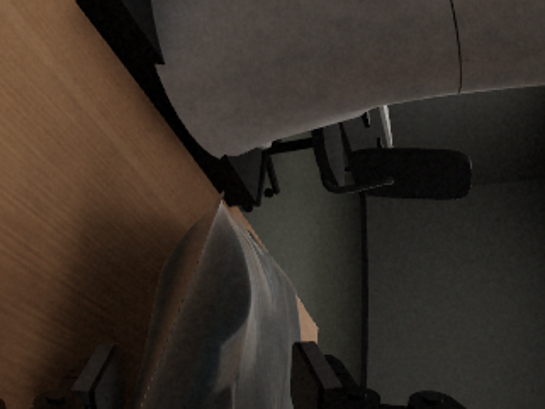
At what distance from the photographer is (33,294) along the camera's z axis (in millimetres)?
141

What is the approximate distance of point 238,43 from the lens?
8.23 inches

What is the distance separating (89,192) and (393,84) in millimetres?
151

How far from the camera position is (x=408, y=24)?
0.638 feet

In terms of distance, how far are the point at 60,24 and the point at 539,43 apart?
0.696ft

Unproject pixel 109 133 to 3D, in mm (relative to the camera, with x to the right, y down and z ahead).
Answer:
(-72, -33, 196)

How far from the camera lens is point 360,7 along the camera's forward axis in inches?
7.67

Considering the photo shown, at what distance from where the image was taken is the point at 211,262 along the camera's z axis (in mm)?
140

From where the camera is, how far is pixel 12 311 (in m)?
0.131

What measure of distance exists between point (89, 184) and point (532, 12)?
20.8 cm

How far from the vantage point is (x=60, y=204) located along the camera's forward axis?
0.527ft

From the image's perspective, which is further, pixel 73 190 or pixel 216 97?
pixel 216 97

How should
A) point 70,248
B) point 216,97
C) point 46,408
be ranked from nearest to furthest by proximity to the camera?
1. point 46,408
2. point 70,248
3. point 216,97

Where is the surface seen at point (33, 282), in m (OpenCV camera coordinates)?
(-0.082, 0.026, 0.142)

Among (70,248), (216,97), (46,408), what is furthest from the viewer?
(216,97)

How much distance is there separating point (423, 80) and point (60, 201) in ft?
0.574

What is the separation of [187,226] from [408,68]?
14.3 cm

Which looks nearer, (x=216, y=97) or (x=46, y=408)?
(x=46, y=408)

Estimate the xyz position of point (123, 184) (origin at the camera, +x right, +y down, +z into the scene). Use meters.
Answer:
(-0.067, -0.010, 0.201)

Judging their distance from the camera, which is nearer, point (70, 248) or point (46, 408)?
point (46, 408)

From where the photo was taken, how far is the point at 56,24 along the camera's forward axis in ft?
0.553

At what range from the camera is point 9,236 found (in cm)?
13.5
